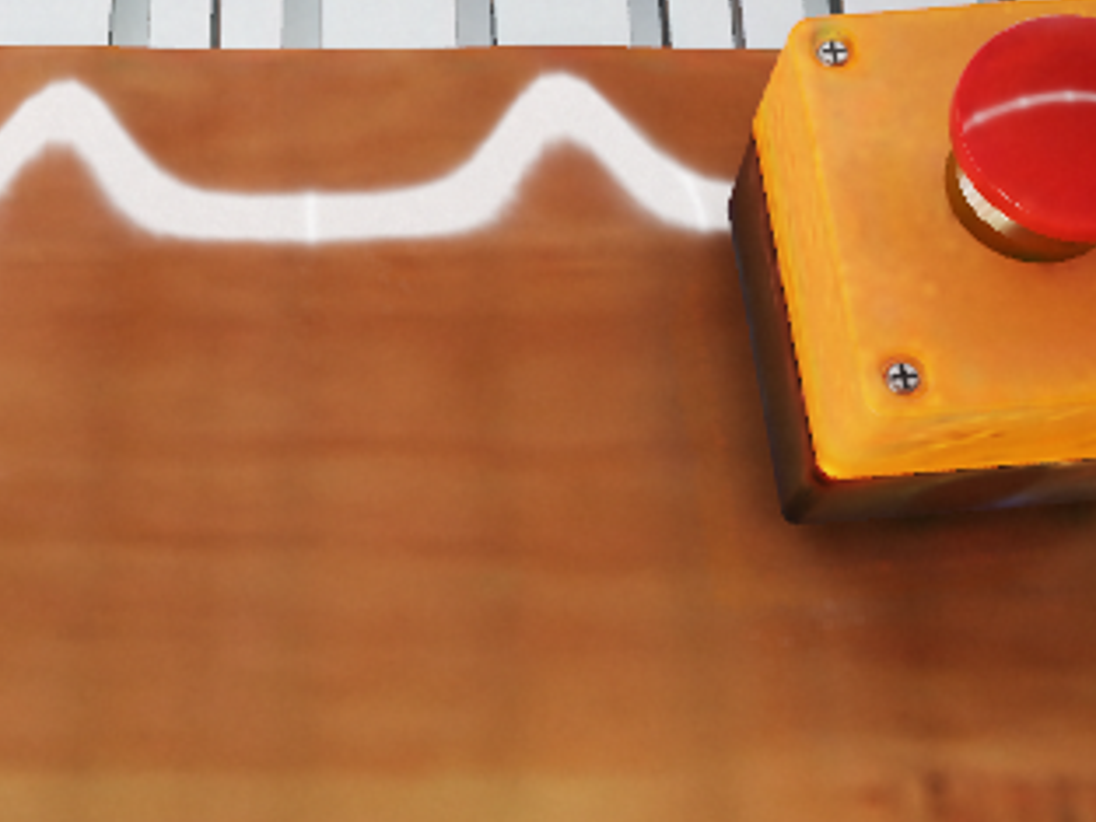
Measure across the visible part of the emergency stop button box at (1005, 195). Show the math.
True size ≈ 9.6 cm
Edge pixels: (989, 3), (1031, 506)
Size in the image = √((1031 − 989)² + (506 − 3)²) = 505 px
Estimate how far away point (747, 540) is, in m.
0.311
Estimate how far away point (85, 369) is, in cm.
32.6
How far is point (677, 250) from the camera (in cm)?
33.3
